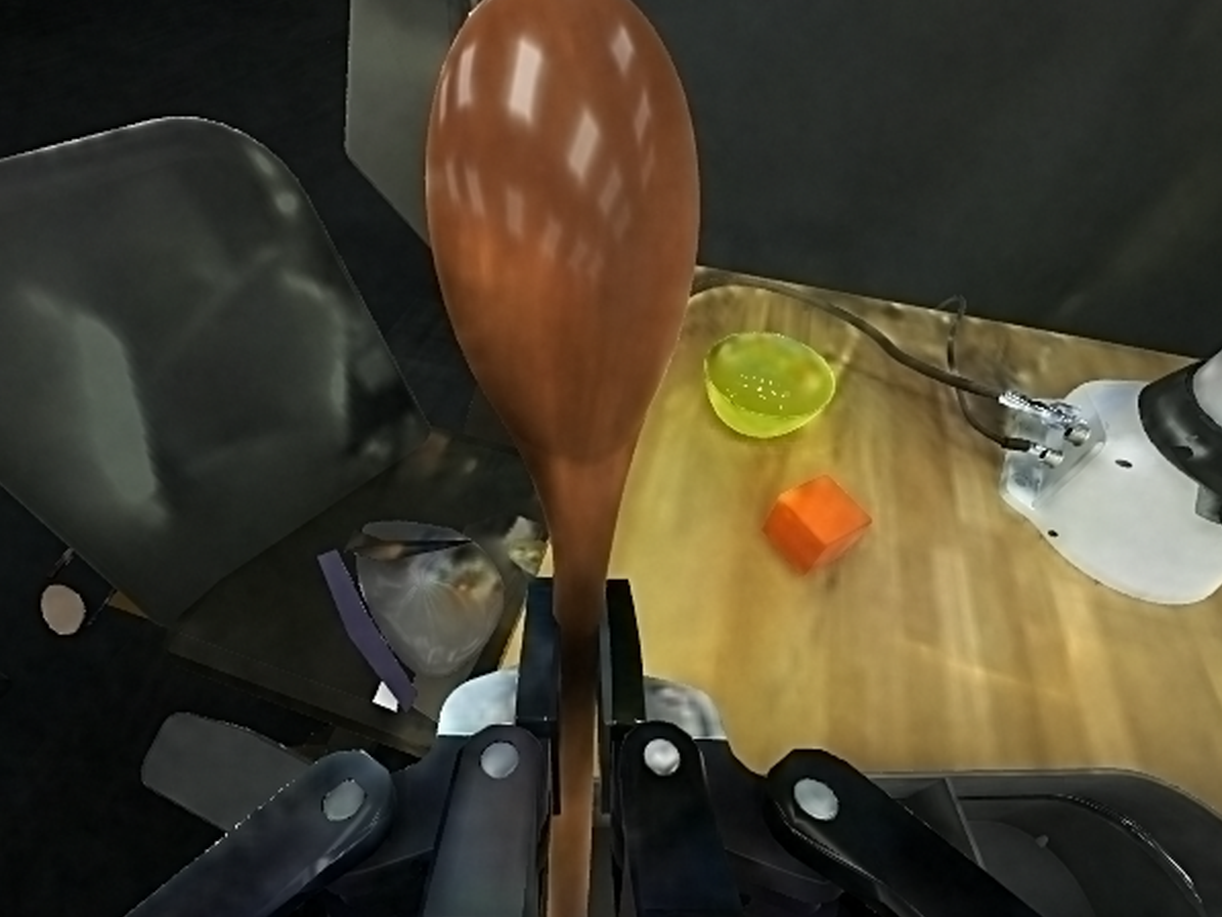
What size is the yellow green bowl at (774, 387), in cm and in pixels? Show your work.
Physical span ≈ 12.3 cm
Opposite edges: (706, 384), (835, 384)
Span in pixels = 835 − 706 = 129 px
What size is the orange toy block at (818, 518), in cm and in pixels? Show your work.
Physical span ≈ 6.8 cm
Opposite edges: (783, 554), (845, 492)
Span in pixels = √((845 − 783)² + (554 − 492)²) = 88 px
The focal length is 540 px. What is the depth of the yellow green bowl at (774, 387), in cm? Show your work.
Distance = focal length × physical span / span in pixels = 540 × 12.3 / 129 = 51.5 cm
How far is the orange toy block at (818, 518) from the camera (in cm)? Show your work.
Distance = focal length × physical span / span in pixels = 540 × 6.8 / 88 = 41.7 cm
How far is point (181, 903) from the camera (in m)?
0.056
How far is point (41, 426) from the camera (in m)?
0.531
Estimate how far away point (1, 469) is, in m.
0.526
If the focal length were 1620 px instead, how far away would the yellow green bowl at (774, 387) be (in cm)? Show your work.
Distance = focal length × physical span / span in pixels = 1620 × 12.3 / 129 = 154.5 cm
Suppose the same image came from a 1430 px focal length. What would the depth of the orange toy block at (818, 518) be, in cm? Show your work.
Distance = focal length × physical span / span in pixels = 1430 × 6.8 / 88 = 110.5 cm
